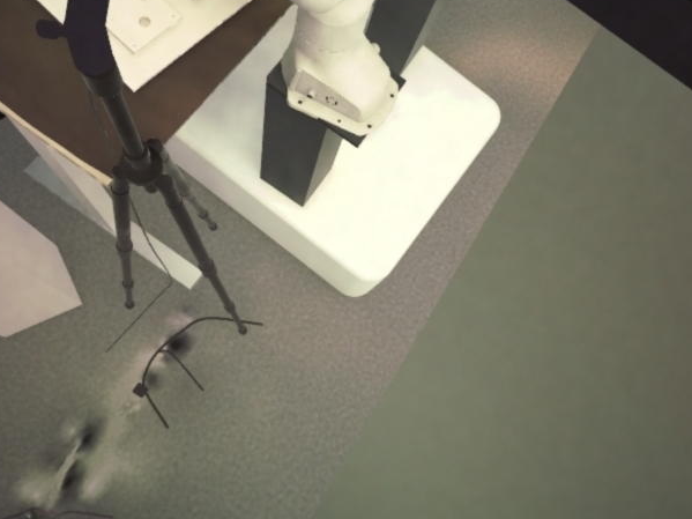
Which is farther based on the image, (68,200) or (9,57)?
(68,200)

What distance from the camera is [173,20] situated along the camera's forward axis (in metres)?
1.009

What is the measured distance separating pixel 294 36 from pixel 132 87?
11.58 inches

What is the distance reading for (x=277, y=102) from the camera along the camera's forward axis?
3.592 feet

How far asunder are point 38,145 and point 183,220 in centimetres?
46.4

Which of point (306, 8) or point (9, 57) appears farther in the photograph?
point (9, 57)

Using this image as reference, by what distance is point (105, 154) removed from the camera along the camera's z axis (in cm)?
94.8

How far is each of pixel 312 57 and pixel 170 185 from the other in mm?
320

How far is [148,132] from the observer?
96.9 centimetres

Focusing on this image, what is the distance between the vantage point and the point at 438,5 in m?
1.434

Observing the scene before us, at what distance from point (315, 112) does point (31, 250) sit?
2.765 feet

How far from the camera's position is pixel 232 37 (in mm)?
1038

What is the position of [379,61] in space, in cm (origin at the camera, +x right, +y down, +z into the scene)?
(5.9, -34.6, 98.5)

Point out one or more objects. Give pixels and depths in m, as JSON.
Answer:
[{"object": "black tripod stand", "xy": [142, 172], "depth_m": 0.797}]

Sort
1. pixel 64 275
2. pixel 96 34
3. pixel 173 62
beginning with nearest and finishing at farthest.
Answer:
pixel 96 34
pixel 173 62
pixel 64 275

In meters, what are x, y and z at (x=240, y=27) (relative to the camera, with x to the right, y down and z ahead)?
(-0.195, -0.431, 1.046)

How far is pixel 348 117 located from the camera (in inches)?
40.29

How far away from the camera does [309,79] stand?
0.965 metres
